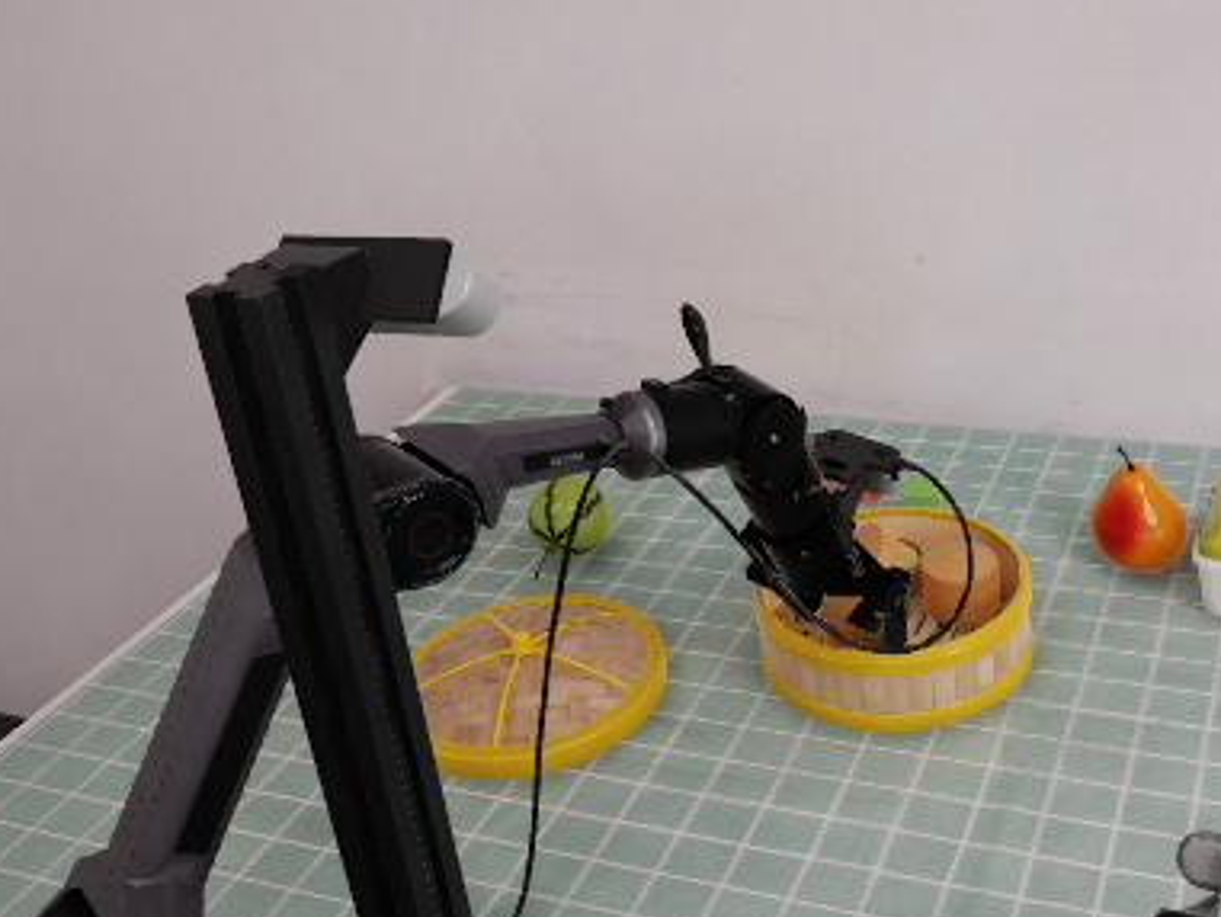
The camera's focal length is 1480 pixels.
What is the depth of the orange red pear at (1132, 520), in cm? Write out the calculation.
Physical size ≈ 8.1 cm
Endpoints: (1102, 490), (1172, 561)
Size in the image = √((1172 - 1102)² + (561 - 490)²) = 100 px
Depth = focal length × physical size / size in the image = 1480 × 8.1 / 100 = 119.9 cm
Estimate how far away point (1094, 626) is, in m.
1.19
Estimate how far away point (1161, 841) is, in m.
0.97
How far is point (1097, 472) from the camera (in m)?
1.42
